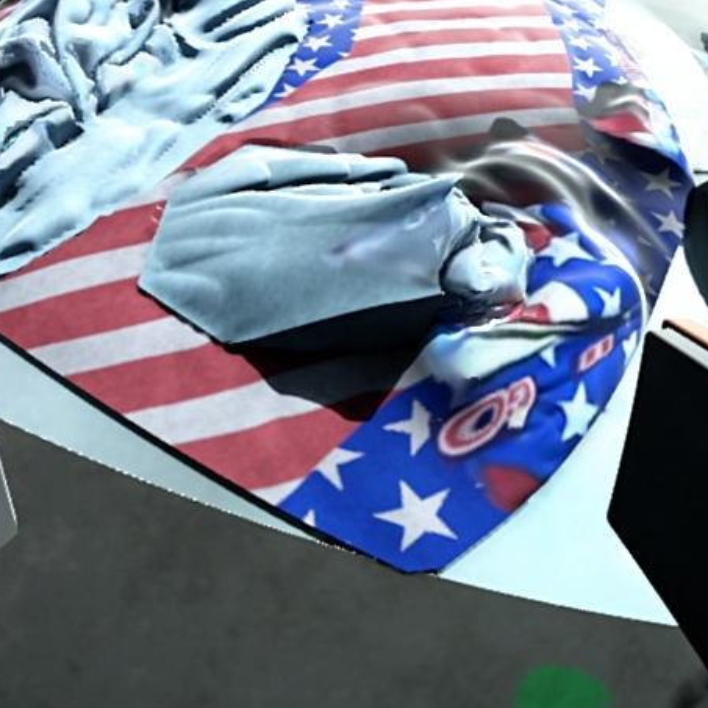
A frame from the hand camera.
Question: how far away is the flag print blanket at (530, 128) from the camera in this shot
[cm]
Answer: About 46.4 centimeters from the camera.

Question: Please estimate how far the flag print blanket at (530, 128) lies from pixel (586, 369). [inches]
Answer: 9.8 inches or so.

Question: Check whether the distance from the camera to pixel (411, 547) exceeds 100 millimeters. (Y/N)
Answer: Y

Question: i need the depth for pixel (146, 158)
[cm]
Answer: The camera is 39.4 centimeters from pixel (146, 158).

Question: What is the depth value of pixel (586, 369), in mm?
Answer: The depth is 305 millimeters.

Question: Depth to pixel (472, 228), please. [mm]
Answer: Its depth is about 292 millimeters.

